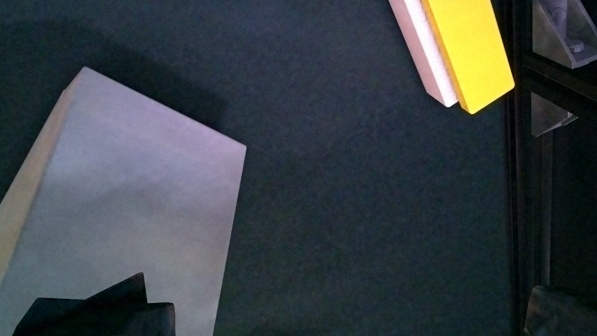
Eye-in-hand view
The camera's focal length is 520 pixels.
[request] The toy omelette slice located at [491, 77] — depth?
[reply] 24.0 cm.
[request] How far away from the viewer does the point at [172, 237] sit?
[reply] 18.8 cm.
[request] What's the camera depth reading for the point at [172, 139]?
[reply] 20.5 cm.
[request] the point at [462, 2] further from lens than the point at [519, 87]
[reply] No.
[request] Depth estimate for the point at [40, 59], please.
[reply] 21.1 cm.
